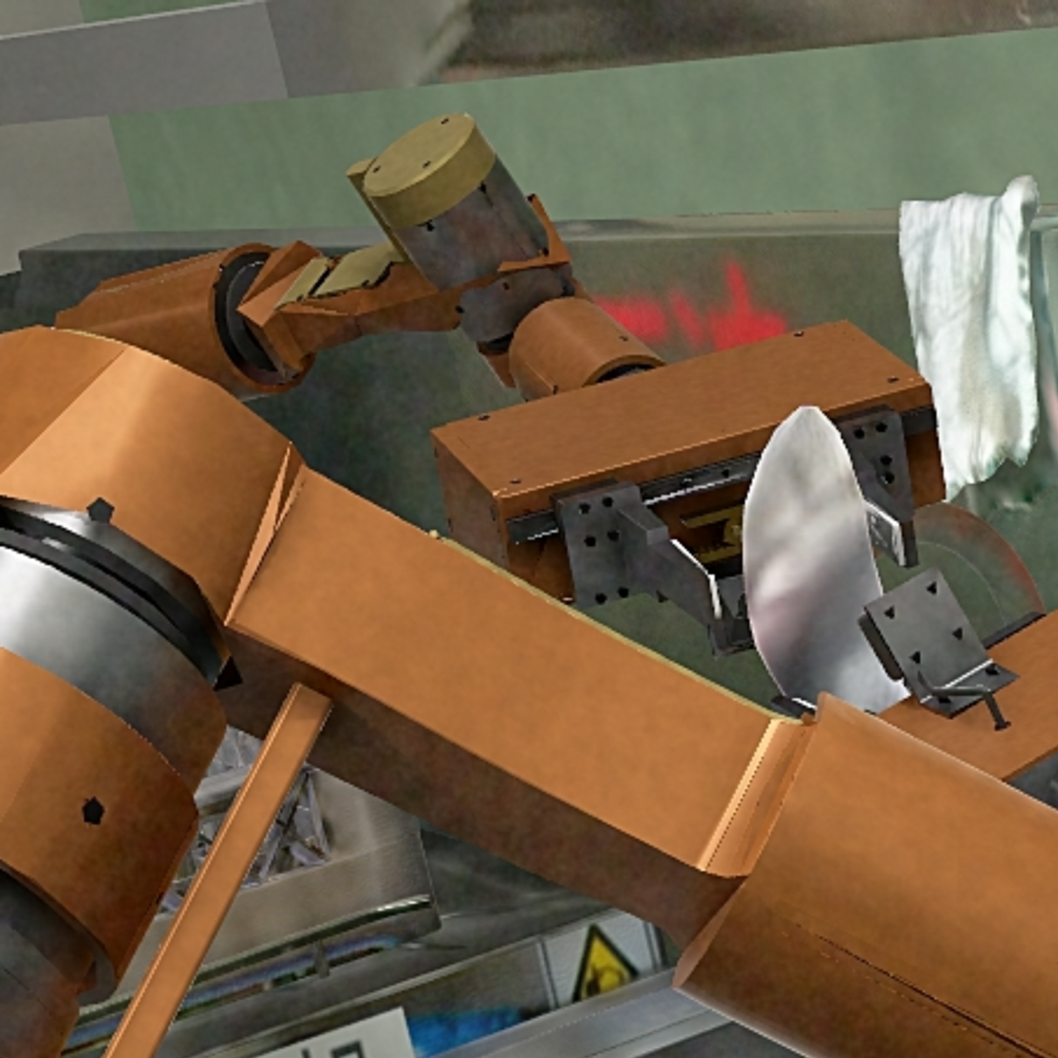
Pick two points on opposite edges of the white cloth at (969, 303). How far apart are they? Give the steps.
Physical size: about 13.6 cm
Endpoints: (969, 194), (969, 483)
Size in the image = 483 - 194 = 289 px
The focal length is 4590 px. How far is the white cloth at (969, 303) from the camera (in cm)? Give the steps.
Distance = focal length * physical size / size in the image = 4590 * 13.6 / 289 = 216.0 cm
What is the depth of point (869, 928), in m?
0.877
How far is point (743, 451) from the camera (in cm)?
153.8
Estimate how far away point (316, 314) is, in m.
1.753
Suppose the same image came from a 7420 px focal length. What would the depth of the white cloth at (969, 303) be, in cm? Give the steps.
Distance = focal length * physical size / size in the image = 7420 * 13.6 / 289 = 349.2 cm
